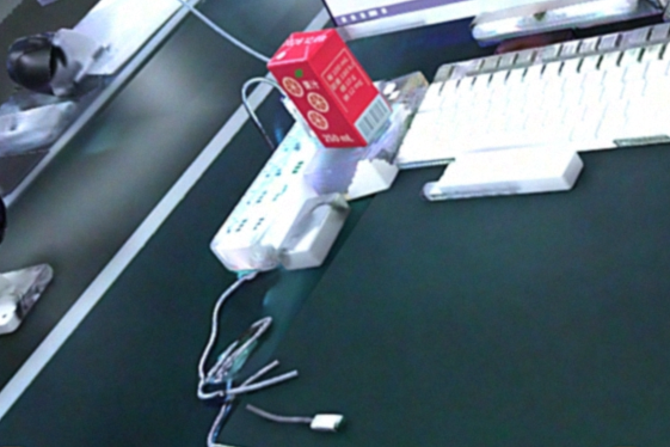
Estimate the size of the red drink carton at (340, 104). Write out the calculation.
True span ≈ 13.0 cm
Endpoints: (291, 34), (368, 143)
Span in the image = sqrt((368 - 291)^2 + (143 - 34)^2) = 133 px
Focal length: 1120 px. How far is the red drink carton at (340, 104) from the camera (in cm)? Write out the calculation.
Distance from the camera = focal length * true span / span in the image = 1120 * 13.0 / 133 = 109.5 cm
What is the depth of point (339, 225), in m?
1.082
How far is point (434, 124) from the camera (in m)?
1.074
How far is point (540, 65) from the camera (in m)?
1.029
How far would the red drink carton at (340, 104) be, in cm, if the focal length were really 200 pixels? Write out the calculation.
Distance from the camera = focal length * true span / span in the image = 200 * 13.0 / 133 = 19.5 cm
